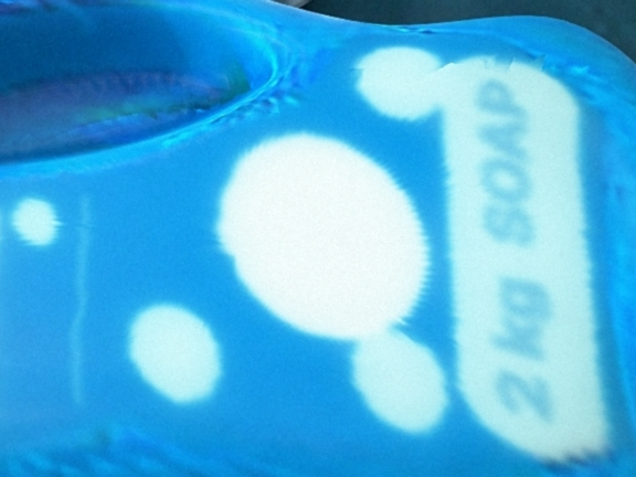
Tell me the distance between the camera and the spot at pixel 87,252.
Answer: Roughly 408 millimeters.
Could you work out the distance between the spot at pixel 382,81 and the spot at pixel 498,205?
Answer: Roughly 38 millimeters.
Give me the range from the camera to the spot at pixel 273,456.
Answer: Roughly 398 millimeters.
